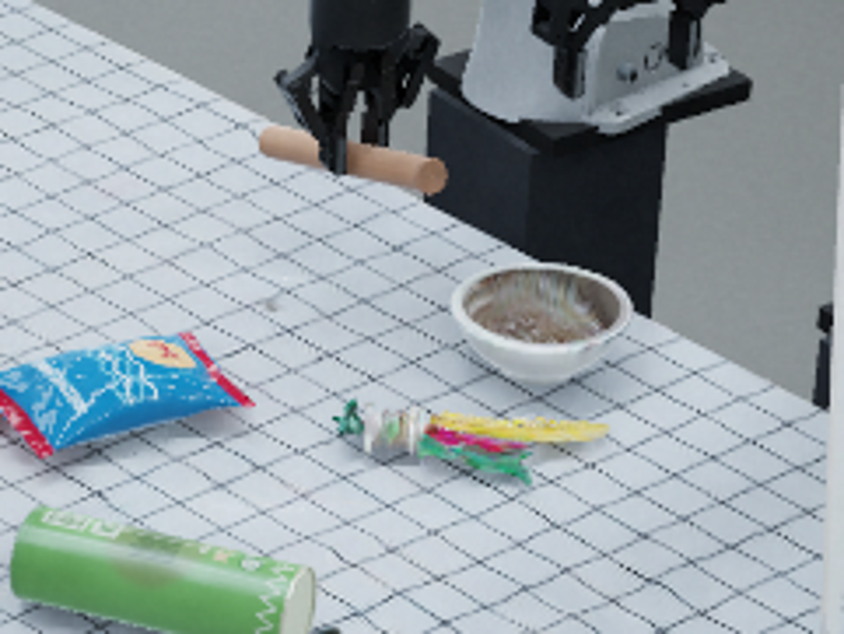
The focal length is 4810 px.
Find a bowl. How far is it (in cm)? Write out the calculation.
Pixel: (600, 317)
Edges: (458, 324), (630, 324)
Apparent size = 630 - 458 = 172 px
Real size ≈ 12.6 cm
Depth = focal length * real size / apparent size = 4810 * 12.6 / 172 = 352.4 cm
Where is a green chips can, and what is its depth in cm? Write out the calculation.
Pixel: (257, 600)
Edges: (21, 551), (314, 617)
Apparent size = sqrt((314 - 21)^2 + (617 - 551)^2) = 300 px
Real size ≈ 20.6 cm
Depth = focal length * real size / apparent size = 4810 * 20.6 / 300 = 330.3 cm
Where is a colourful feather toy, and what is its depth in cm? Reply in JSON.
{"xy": [436, 436], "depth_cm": 348.0}
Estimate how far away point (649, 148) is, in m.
3.951
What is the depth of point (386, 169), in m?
3.563
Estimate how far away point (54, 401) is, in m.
3.497
